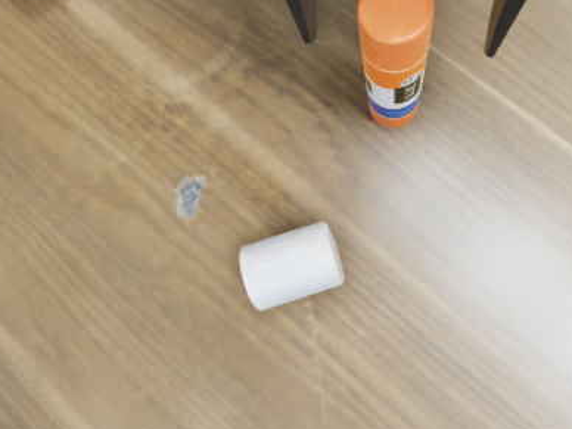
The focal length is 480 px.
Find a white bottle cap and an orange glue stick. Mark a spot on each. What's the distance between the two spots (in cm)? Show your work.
White bottle cap: pixel (300, 274), depth: about 22.8 cm
Orange glue stick: pixel (388, 92), depth: about 21.4 cm
Gap across the image: about 9.3 cm
Depth gap = 22.8 - 21.4 = 1.4 cm
Straight-line distance = sqrt(gap across the image^2 + depth gap^2) = sqrt(9.3^2 + 1.4^2) = 9.4 cm
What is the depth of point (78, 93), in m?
0.297
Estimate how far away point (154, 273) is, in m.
0.270
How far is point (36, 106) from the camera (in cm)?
29.9
